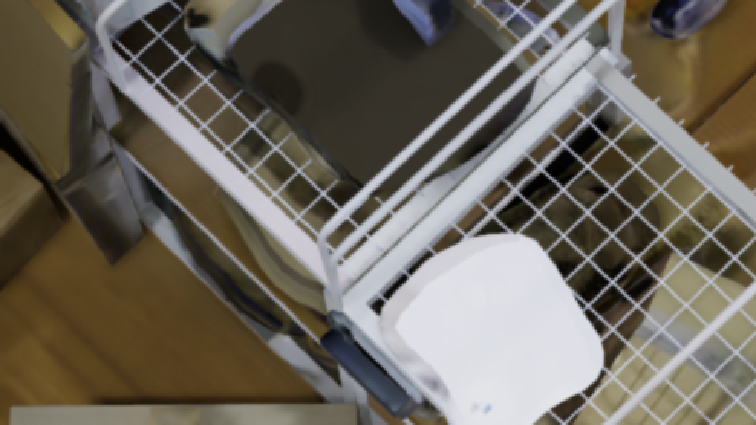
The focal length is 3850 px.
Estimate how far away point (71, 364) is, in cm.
506.5
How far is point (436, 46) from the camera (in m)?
4.450
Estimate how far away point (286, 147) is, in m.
4.649
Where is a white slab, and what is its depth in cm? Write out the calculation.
Position in the image: (495, 337)
Opposite edges: (433, 255), (547, 409)
Apparent size = √((547 - 433)² + (409 - 255)²) = 192 px
Physical size ≈ 22.3 cm
Distance = focal length × physical size / apparent size = 3850 × 22.3 / 192 = 447.2 cm
